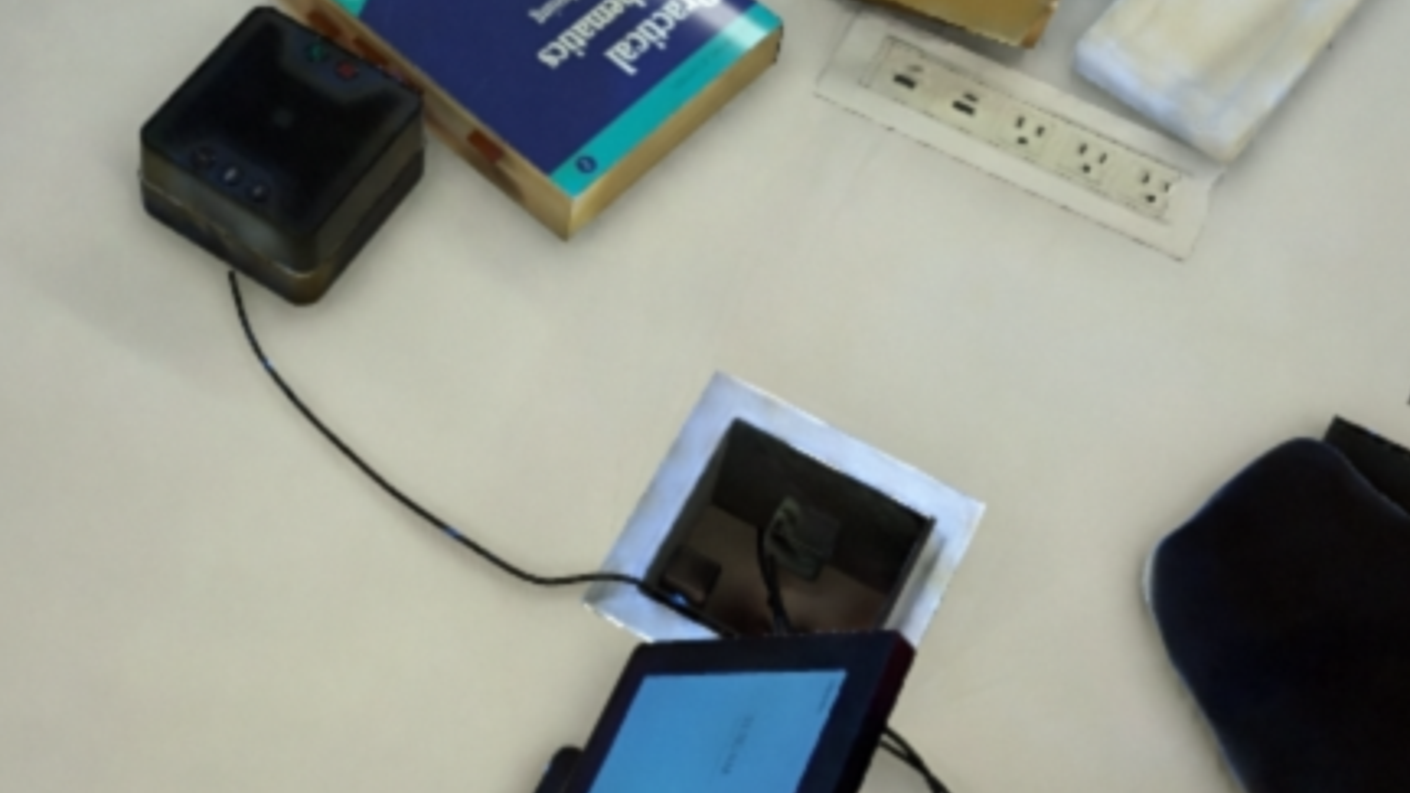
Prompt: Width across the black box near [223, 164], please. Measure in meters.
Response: ~0.14 meters

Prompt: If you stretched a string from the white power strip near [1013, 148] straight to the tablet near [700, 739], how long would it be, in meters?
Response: ~0.47 meters

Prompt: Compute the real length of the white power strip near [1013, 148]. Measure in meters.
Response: ~0.24 meters

